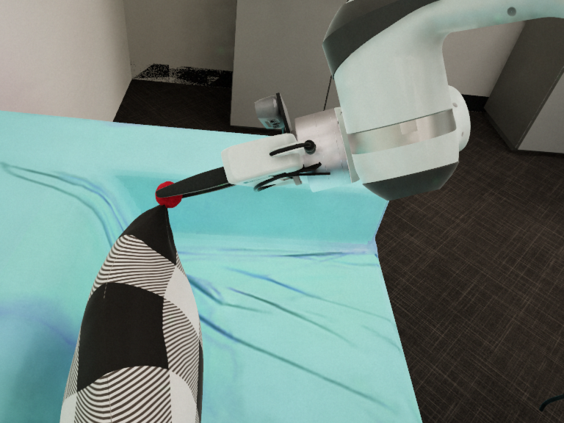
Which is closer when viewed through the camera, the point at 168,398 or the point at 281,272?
the point at 168,398

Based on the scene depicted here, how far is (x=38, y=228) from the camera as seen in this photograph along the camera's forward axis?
28.32 inches

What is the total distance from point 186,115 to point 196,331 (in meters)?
1.87

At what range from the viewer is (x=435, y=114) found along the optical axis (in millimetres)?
359

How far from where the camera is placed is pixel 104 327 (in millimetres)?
406

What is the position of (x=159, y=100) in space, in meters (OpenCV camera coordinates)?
(-0.650, -0.588, 2.298)

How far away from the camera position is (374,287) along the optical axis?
96.2cm

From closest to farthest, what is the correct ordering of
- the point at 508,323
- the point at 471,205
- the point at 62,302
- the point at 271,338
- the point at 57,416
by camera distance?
the point at 57,416
the point at 62,302
the point at 271,338
the point at 508,323
the point at 471,205

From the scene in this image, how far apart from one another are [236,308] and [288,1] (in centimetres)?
136.9

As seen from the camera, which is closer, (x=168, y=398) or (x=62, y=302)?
(x=168, y=398)

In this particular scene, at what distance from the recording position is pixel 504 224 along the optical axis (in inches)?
75.15

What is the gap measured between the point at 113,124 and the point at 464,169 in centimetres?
178.7

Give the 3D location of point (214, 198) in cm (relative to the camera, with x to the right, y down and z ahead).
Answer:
(-14.5, -2.7, 92.3)

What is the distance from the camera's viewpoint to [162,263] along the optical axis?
1.617 feet

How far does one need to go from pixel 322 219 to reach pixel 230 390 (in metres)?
0.41

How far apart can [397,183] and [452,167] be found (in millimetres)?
49

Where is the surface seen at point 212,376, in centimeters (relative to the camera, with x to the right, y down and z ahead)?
(-12.3, 29.2, 76.6)

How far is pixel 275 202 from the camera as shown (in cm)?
93.6

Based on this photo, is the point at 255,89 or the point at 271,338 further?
the point at 255,89

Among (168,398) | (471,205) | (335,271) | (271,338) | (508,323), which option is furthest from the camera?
(471,205)

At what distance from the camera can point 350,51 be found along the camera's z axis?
35.8cm

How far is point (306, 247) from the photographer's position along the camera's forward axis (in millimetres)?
1018

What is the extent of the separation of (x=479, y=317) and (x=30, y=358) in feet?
4.60
